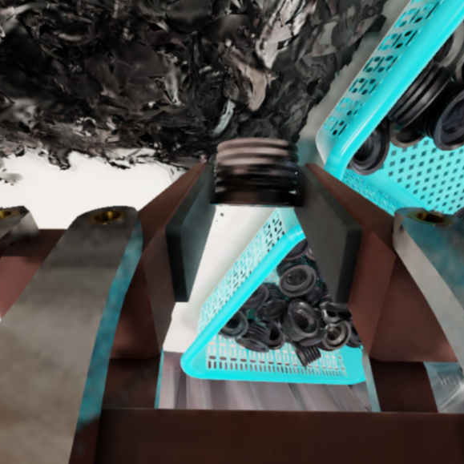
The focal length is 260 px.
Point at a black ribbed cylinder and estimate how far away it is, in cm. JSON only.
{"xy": [261, 162], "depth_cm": 8.8}
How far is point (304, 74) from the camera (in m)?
0.161
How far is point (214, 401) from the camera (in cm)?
34.5
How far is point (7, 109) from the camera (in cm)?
12.4
